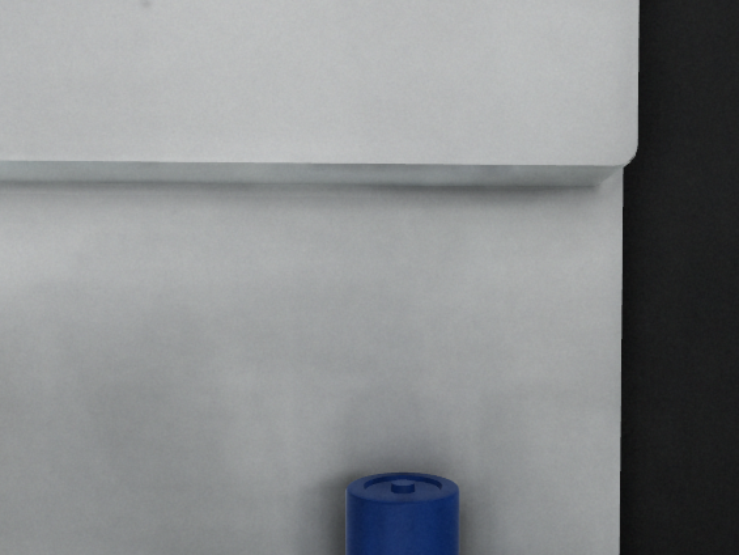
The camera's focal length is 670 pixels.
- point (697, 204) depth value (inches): 3.8
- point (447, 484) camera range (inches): 3.4
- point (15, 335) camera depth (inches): 3.9
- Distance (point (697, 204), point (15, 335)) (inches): 4.0
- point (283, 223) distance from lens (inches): 3.8
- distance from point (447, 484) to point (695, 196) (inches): 2.2
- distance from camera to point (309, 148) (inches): 3.2
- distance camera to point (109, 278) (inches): 3.8
